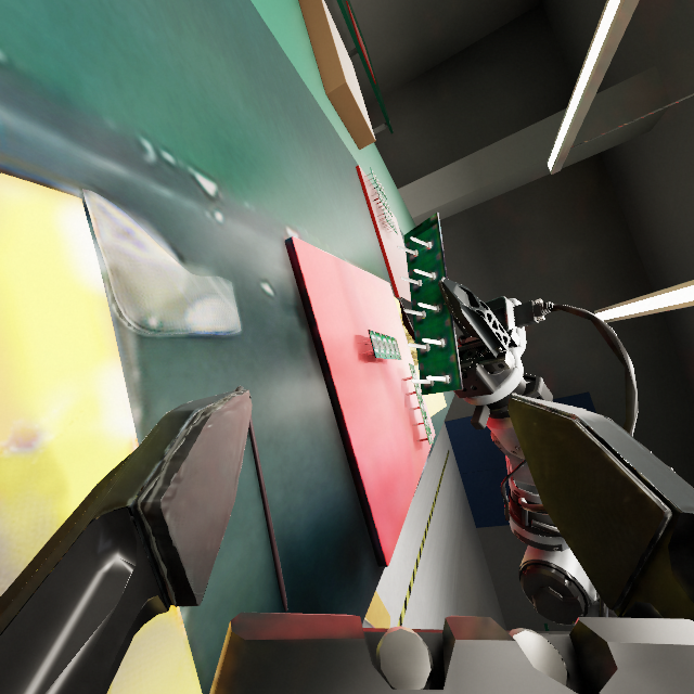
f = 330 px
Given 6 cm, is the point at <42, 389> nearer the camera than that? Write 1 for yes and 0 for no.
0

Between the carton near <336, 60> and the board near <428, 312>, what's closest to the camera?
the board

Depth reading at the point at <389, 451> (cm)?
46.8 cm

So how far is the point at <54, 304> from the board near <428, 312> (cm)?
24.3 cm

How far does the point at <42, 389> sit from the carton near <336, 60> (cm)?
102.8 cm

